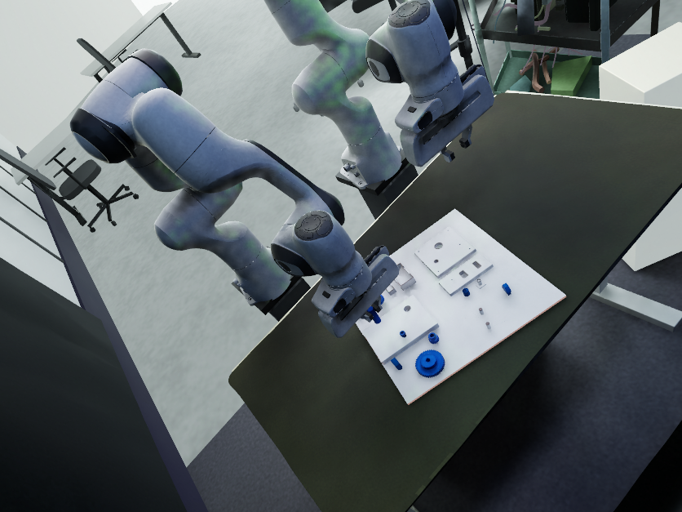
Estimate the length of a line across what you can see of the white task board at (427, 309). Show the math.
Physical size ≈ 38.3 cm
Endpoints: (372, 348), (511, 252)
Apparent size = √((511 − 372)² + (348 − 252)²) = 169 px
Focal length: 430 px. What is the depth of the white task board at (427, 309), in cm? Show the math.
Depth = focal length × physical size ÷ apparent size = 430 × 38.3 ÷ 169 = 97.4 cm
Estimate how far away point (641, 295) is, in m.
1.620
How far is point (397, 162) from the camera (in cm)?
132.2
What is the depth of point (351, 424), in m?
0.943
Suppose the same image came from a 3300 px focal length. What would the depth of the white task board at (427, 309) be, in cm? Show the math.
Depth = focal length × physical size ÷ apparent size = 3300 × 38.3 ÷ 169 = 747.9 cm
